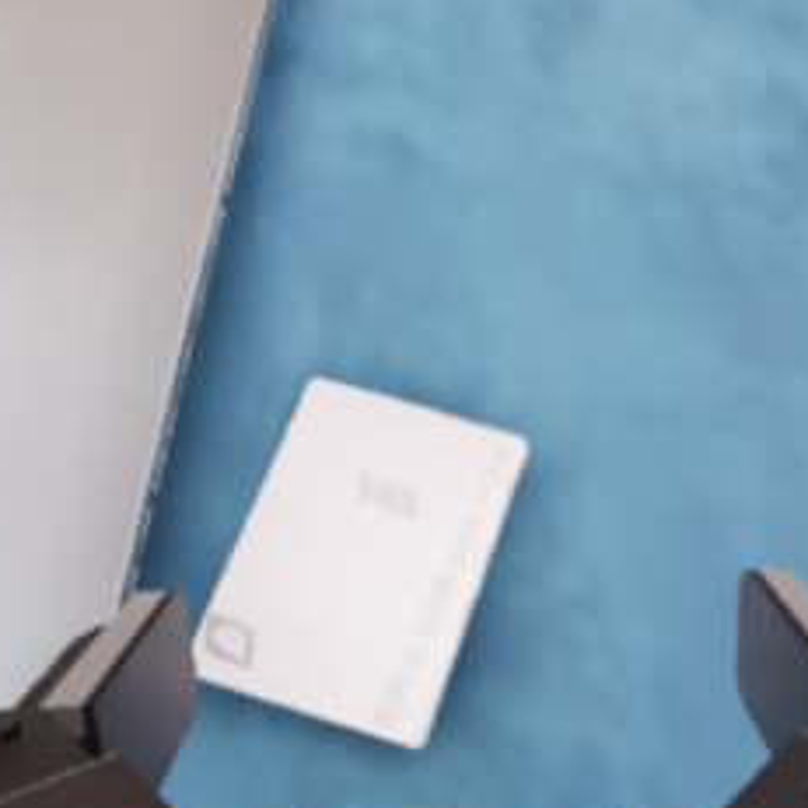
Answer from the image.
Grasp planning: width of the white rectangular box near (320, 627)?
[A] 3.7 inches
[B] 2.1 inches

[B] 2.1 inches

